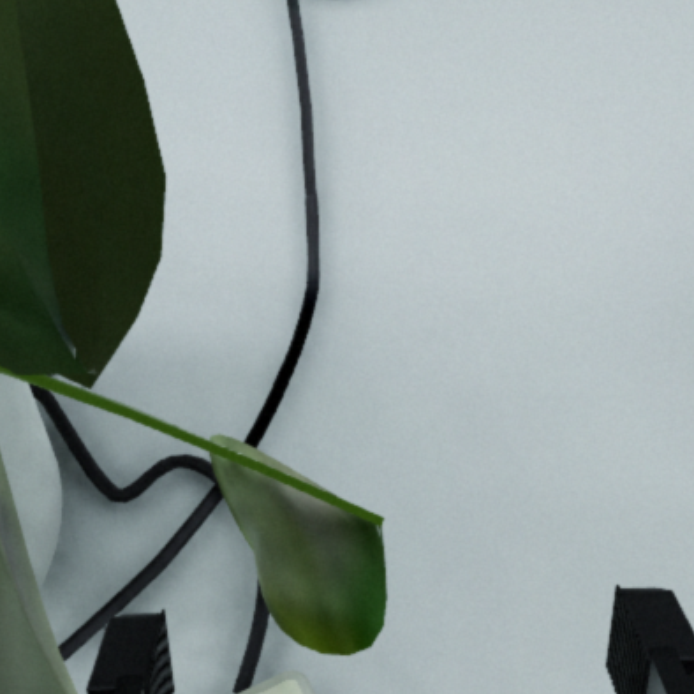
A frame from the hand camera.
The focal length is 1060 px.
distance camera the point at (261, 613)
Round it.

28 cm.

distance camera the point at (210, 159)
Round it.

38 cm.

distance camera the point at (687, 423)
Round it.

32 cm.

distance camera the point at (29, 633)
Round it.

12 cm.

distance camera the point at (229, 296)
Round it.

35 cm.

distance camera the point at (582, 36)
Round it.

41 cm.

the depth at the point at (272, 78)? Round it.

40 cm.

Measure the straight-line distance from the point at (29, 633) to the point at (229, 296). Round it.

24 cm.

